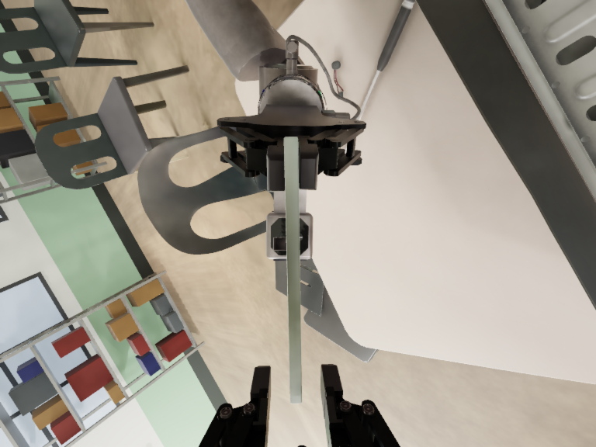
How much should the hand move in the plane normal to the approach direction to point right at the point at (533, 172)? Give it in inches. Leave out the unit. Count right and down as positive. (6.1, -3.9)
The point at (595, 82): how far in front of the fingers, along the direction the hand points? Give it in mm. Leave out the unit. 48
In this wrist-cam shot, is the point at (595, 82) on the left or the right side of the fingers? right
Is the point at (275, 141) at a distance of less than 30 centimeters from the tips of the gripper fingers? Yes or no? yes
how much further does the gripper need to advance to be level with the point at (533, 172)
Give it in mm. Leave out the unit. 62
